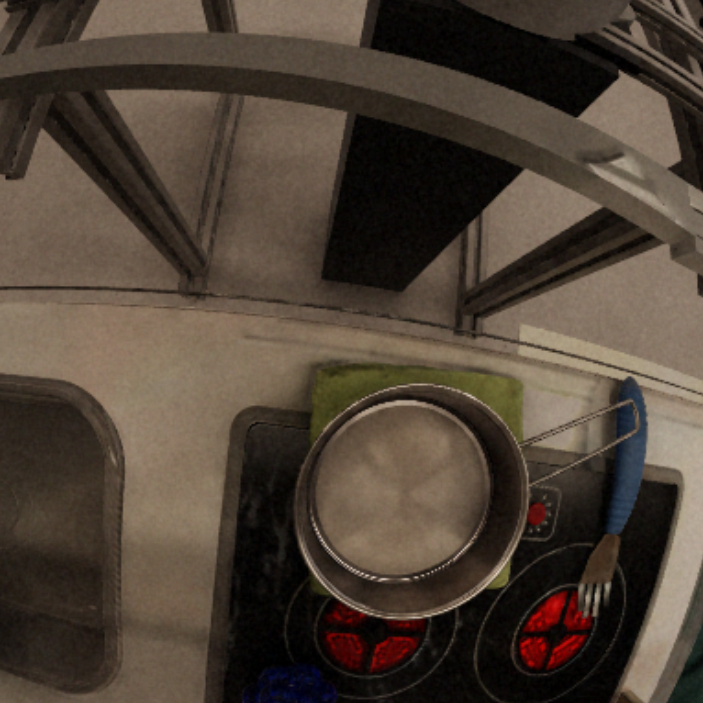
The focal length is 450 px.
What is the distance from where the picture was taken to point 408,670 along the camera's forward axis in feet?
0.631

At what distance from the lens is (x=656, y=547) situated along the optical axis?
22.0 centimetres

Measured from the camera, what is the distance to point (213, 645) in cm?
18.1

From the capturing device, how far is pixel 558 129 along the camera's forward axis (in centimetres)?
17.5

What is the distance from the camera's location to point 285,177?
772mm

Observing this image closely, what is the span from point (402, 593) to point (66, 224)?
85.4cm

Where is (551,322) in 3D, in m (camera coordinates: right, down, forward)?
(0.385, -0.069, 0.806)

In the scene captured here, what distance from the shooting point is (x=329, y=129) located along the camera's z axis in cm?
79.5

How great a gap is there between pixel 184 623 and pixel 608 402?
26.2 cm

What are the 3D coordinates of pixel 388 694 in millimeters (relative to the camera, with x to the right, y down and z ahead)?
(27, 182, 189)

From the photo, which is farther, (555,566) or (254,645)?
(555,566)

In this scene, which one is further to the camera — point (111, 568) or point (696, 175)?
point (696, 175)

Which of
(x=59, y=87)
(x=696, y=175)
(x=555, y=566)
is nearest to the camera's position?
(x=59, y=87)

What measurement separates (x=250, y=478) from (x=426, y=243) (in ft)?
1.361

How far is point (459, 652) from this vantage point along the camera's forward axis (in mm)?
197

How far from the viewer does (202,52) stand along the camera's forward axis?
15.9 centimetres

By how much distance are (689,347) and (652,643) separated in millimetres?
894

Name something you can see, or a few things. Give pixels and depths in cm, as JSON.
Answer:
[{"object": "fork", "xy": [632, 472], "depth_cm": 20.6}, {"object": "silver pot", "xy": [417, 538], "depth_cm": 19.4}]
